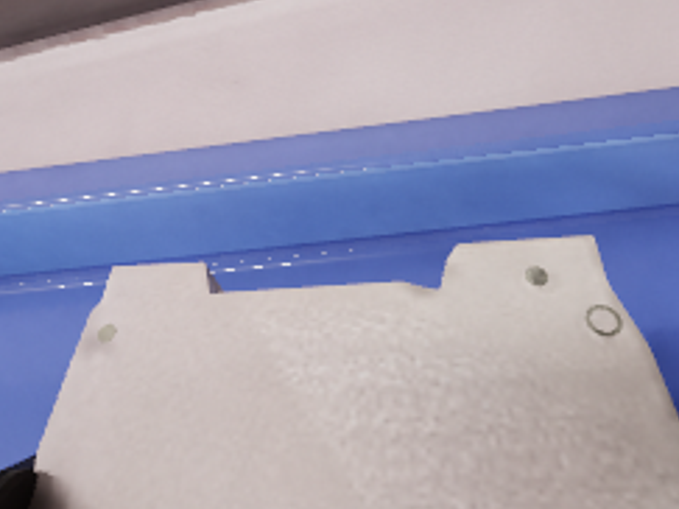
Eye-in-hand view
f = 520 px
estimated depth of the spot at pixel (124, 328) - 7 cm
far object the spot at pixel (236, 208) vs the spot at pixel (331, 323) - The spot at pixel (236, 208)
the spot at pixel (593, 460) depth (from camera) - 6 cm
the spot at pixel (71, 255) vs the spot at pixel (431, 166) farther - The spot at pixel (71, 255)
distance from camera to the spot at pixel (85, 191) - 13 cm
